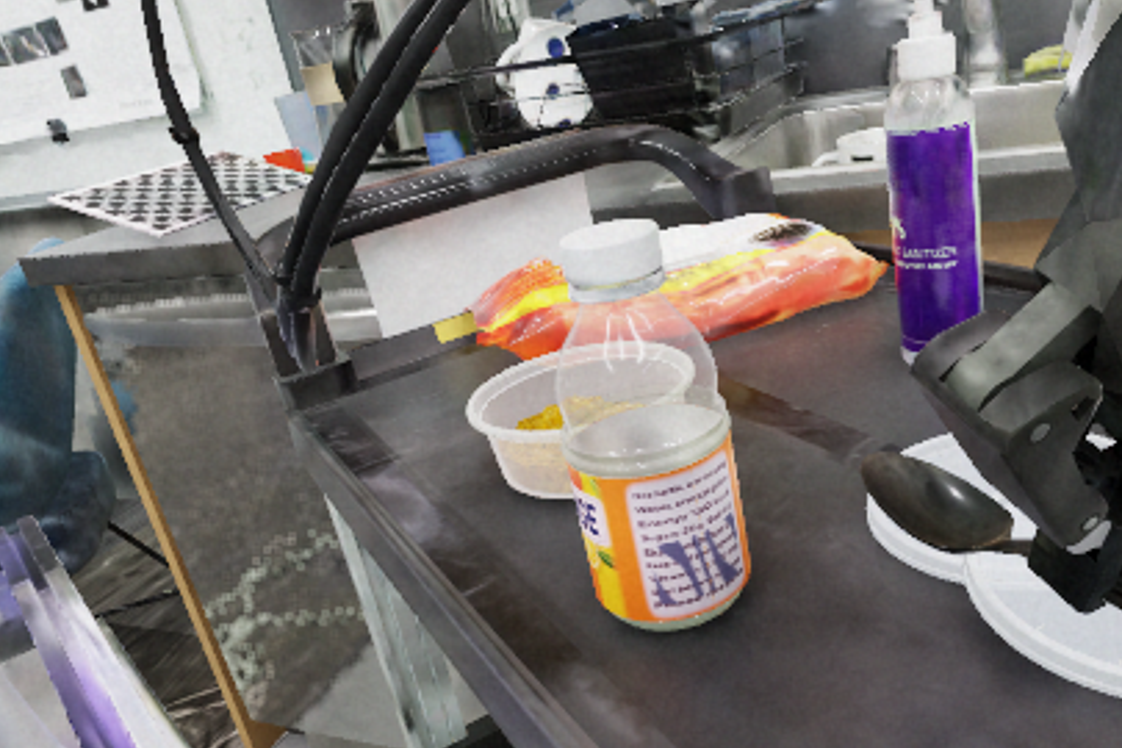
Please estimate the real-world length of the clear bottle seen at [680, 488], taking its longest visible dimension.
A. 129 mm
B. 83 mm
A
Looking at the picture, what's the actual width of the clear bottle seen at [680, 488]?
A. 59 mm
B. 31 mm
A
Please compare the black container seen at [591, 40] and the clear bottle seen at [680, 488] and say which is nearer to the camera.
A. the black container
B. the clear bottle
B
